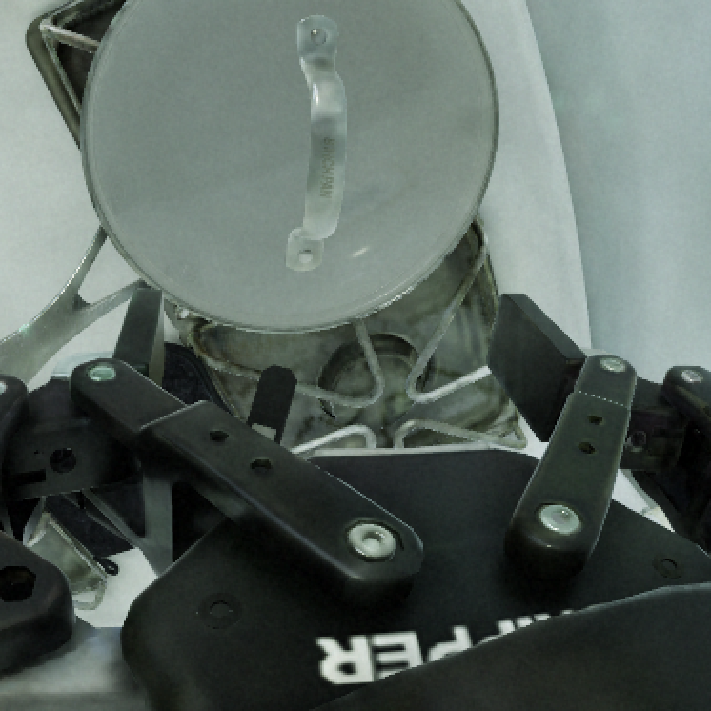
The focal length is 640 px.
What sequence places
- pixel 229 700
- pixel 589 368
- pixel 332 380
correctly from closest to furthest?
pixel 229 700
pixel 589 368
pixel 332 380

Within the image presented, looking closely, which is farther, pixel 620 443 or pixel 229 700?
pixel 620 443

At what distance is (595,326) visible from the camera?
22.69 inches

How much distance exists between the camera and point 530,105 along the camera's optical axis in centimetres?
39.1

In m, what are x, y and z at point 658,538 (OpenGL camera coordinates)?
(0.046, -0.028, -0.088)

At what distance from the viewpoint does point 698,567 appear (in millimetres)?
82

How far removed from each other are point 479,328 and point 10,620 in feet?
1.56

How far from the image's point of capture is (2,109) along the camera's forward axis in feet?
1.01

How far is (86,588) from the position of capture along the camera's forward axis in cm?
53.7

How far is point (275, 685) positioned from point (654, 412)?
97mm

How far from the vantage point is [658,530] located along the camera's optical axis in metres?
0.09

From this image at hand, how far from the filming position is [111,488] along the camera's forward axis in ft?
0.36

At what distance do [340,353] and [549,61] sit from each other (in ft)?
0.88

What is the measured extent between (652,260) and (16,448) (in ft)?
1.43

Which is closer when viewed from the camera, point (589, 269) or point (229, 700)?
point (229, 700)

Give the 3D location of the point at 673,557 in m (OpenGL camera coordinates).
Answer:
(0.047, -0.030, -0.084)

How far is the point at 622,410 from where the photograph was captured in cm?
10.5
